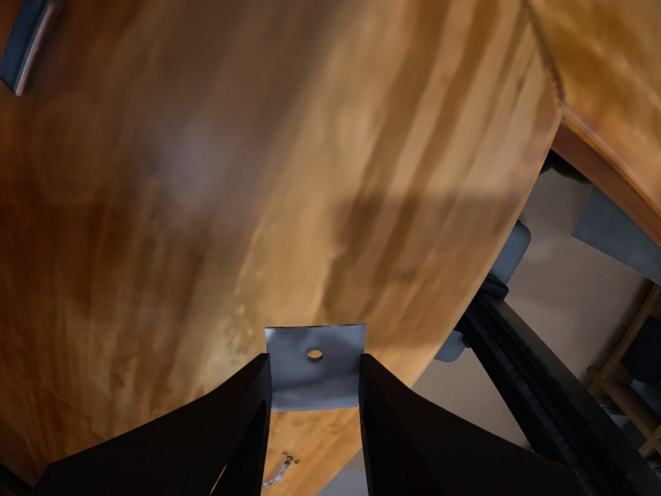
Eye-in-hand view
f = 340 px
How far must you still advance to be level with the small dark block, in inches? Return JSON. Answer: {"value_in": 1.4}
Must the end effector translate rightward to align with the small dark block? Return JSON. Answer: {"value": false}
